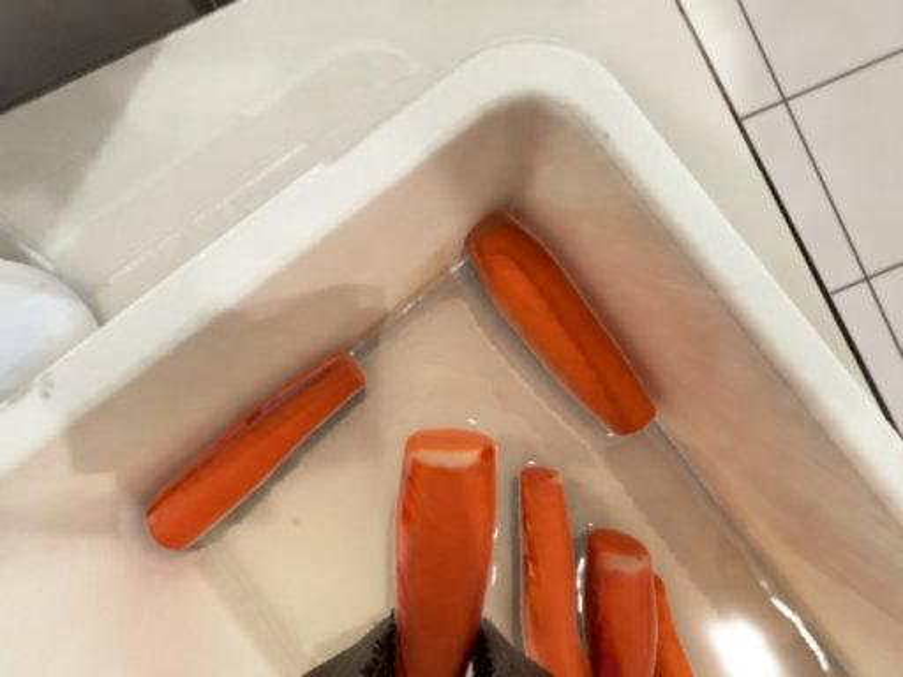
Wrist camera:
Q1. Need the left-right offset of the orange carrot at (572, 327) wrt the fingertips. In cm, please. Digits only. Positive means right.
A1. 5.8

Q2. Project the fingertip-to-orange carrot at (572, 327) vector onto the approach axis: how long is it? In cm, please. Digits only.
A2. 2.8

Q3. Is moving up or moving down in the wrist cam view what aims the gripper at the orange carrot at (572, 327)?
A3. up

